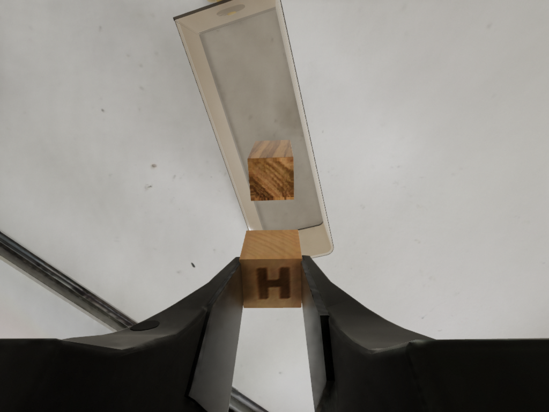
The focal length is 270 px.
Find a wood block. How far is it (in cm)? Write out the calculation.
Location: (262, 156)
Opposite edges: (248, 171), (293, 169)
Span in pixels = √((293 - 248)² + (171 - 169)²) = 45 px
Actual span ≈ 2.9 cm
Depth = focal length · actual span / span in pixels = 270 · 2.9 / 45 = 17.4 cm
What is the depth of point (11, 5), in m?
0.243
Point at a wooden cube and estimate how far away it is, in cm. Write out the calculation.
Location: (273, 286)
Opposite edges: (270, 230), (270, 307)
Span in pixels = 307 - 230 = 77 px
Actual span ≈ 4.0 cm
Depth = focal length · actual span / span in pixels = 270 · 4.0 / 77 = 14.0 cm
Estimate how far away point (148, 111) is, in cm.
27.7
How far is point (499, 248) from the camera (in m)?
0.333
